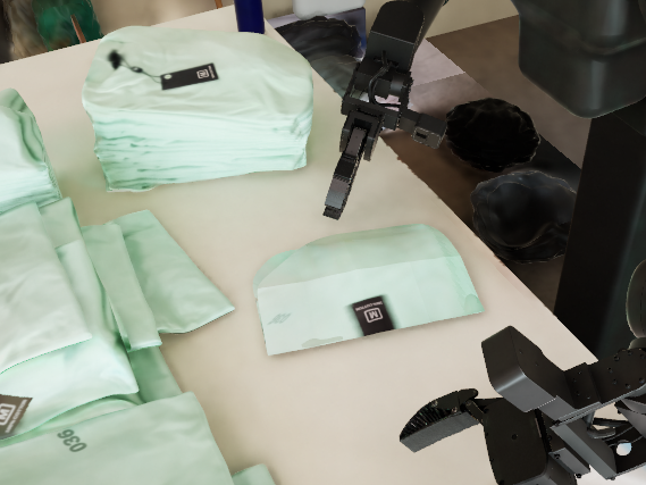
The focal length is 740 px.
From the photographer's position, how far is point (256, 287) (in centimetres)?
109.9

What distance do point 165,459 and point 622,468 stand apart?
476mm

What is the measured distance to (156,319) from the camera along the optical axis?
3.380 feet

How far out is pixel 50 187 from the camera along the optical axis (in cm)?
108.6

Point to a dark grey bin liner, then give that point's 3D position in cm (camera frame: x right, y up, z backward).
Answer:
[523,235], at (65.3, 2.3, -244.4)

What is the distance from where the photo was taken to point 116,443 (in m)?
0.849

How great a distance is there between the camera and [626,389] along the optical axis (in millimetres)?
565

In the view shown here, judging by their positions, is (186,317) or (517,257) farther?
(517,257)

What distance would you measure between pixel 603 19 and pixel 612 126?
0.352m

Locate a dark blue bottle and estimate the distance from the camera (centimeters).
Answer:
[246,8], 167.5 centimeters

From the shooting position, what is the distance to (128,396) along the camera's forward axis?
3.048 ft

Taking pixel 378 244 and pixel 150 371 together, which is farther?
pixel 378 244

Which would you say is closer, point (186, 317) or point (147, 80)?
point (186, 317)

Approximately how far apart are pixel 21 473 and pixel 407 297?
53.8 centimetres

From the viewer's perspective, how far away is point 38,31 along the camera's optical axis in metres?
2.544

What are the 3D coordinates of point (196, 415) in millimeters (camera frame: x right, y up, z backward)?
(-151, -206, -888)

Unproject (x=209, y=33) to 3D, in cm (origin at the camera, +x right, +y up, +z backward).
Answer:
(-22.0, 40.4, -141.2)

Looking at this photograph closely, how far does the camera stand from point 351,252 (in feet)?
3.615

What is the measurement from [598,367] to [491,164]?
2207mm
